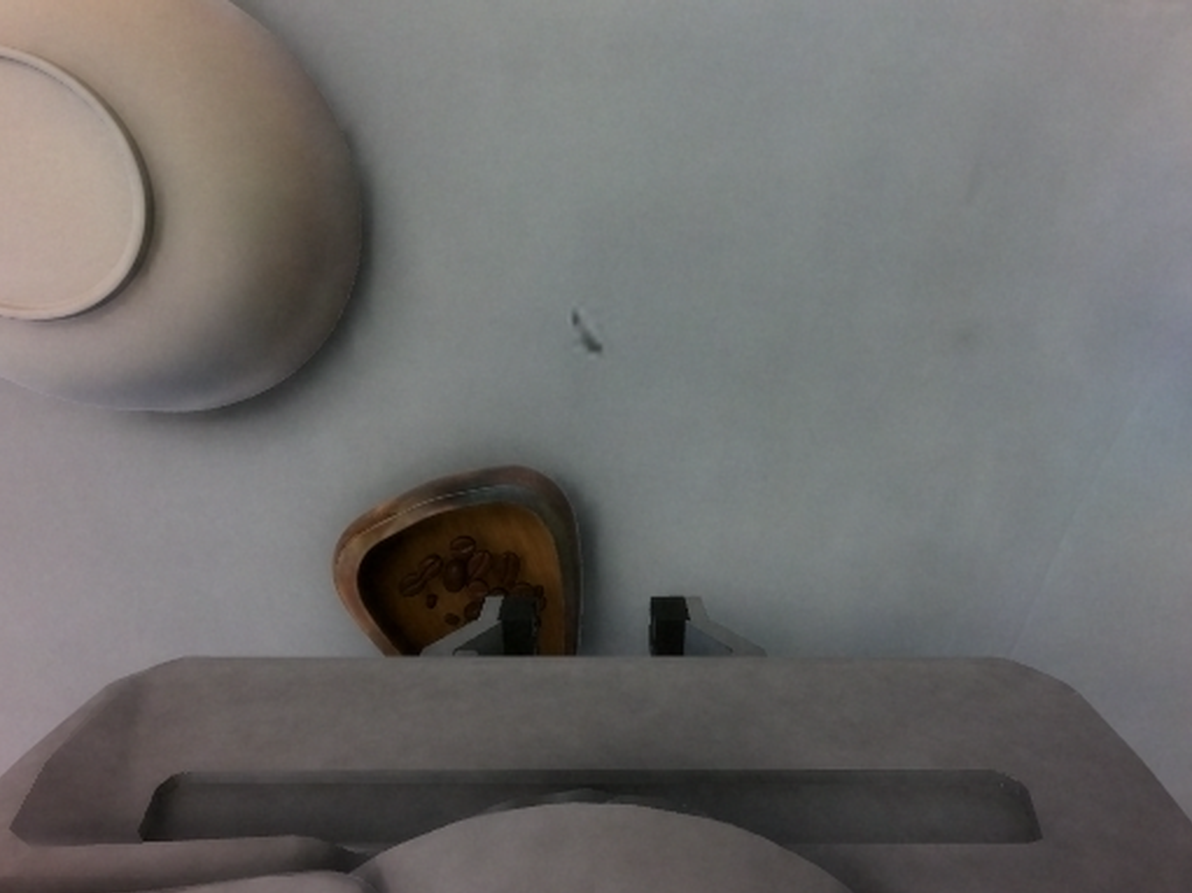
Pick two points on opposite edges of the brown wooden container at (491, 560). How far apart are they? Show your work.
True size ≈ 7.4 cm
Edge pixels: (331, 560), (580, 560)
Size in pixels = 580 − 331 = 249 px
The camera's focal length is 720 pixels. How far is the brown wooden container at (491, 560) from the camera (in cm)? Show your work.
Depth = focal length × true size / size in pixels = 720 × 7.4 / 249 = 21.4 cm
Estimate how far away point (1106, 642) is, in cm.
28.2
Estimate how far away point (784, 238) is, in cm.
22.5
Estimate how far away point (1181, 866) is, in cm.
10.3
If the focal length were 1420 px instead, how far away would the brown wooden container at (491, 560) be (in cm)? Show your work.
Depth = focal length × true size / size in pixels = 1420 × 7.4 / 249 = 42.2 cm
